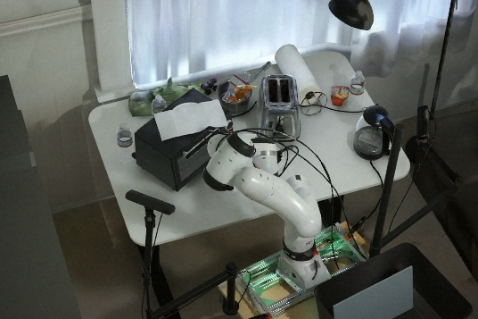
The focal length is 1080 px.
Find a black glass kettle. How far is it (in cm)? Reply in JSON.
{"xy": [370, 144], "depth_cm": 439.6}
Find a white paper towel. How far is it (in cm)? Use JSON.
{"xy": [193, 117], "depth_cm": 436.5}
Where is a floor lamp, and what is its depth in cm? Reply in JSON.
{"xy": [348, 2], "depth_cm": 422.0}
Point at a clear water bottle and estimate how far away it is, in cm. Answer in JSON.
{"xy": [355, 91], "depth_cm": 459.6}
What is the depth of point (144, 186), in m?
4.415
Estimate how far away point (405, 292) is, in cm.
370.2
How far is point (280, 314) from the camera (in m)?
3.960
